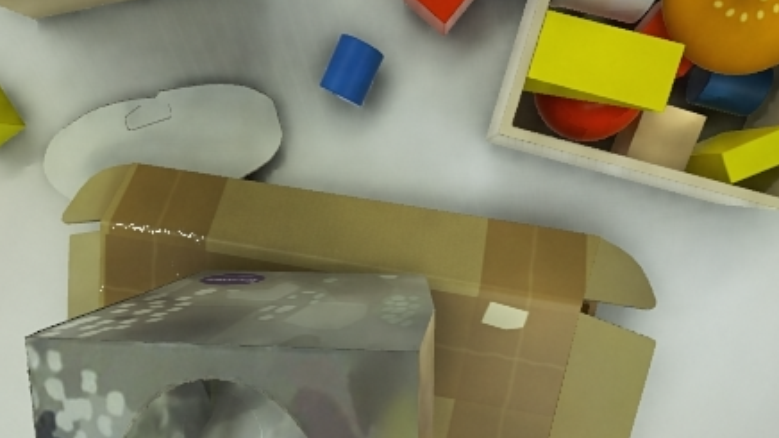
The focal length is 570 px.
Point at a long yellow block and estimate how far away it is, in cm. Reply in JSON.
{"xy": [570, 49], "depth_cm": 24.5}
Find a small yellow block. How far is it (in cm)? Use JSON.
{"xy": [753, 158], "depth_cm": 24.5}
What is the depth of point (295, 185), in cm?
33.0
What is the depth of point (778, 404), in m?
0.33
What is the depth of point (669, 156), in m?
0.28
